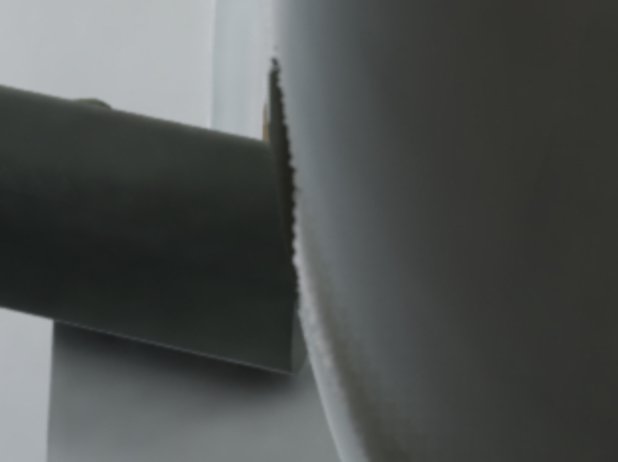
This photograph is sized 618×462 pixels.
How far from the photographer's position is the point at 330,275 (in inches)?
12.89

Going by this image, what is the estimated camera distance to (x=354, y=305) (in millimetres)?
322

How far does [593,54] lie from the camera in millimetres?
271

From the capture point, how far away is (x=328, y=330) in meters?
0.336

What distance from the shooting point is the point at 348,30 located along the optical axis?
30.7 centimetres

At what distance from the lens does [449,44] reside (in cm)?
28.8

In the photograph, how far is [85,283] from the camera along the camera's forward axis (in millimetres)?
532

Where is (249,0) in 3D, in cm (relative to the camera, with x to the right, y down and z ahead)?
(-2.3, -8.9, 108.4)

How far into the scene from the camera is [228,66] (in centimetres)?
110.4

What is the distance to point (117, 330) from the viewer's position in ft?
1.770
